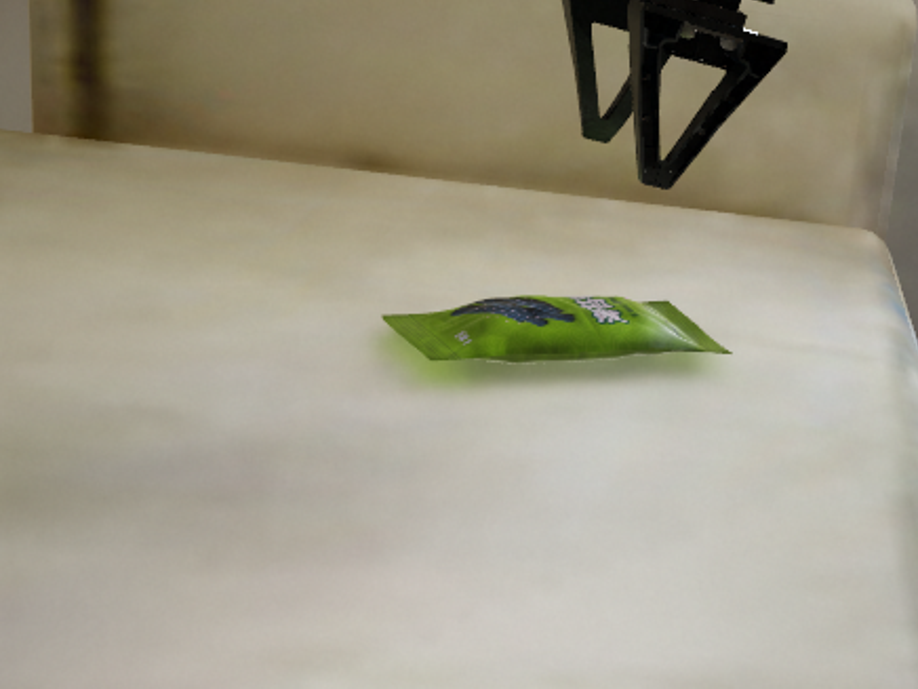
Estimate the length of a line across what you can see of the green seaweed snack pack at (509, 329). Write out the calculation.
True size ≈ 15.0 cm
Edges: (393, 329), (703, 329)
Apparent size = 703 - 393 = 310 px
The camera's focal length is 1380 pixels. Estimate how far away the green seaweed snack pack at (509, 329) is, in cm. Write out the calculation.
Distance = focal length · true size / apparent size = 1380 · 15.0 / 310 = 66.8 cm
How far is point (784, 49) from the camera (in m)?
0.58
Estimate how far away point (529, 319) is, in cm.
62.8
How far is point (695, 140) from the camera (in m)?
0.60
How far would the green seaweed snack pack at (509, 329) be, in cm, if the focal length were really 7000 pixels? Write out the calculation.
Distance = focal length · true size / apparent size = 7000 · 15.0 / 310 = 338.7 cm
